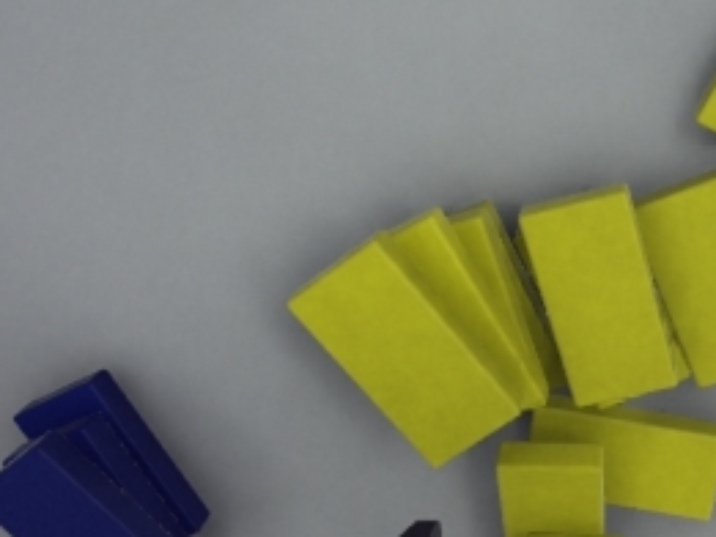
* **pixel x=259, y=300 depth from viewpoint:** 20.7 cm
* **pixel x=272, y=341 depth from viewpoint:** 21.1 cm
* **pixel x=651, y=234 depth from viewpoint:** 17.0 cm
